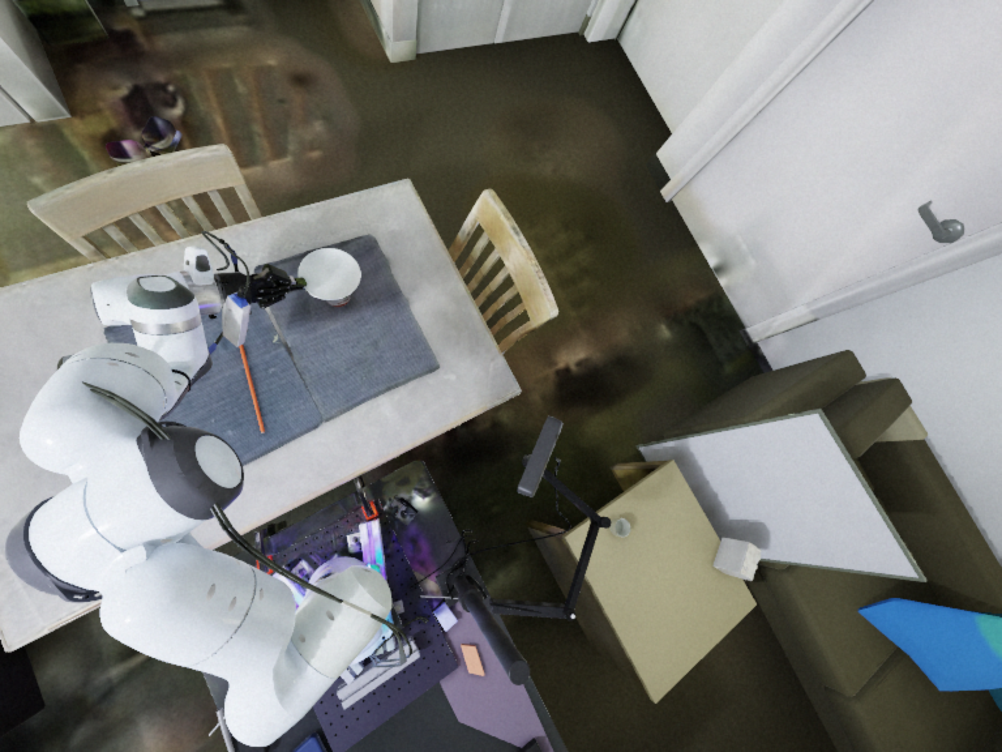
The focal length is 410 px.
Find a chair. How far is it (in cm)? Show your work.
Position in the image: (132, 188)
Edges: (131, 162), (153, 242)
Apparent size = √((153 − 131)² + (242 − 162)²) = 83 px
Real size ≈ 21.2 cm
Distance from the camera = focal length × real size ÷ apparent size = 410 × 21.2 ÷ 83 = 104.7 cm
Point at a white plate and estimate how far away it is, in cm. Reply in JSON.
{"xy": [337, 269], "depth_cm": 98.5}
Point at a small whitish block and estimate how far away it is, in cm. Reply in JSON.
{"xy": [731, 550], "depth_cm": 150.9}
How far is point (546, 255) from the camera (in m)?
2.21
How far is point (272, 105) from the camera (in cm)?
200.0
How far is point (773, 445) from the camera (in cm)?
146.9
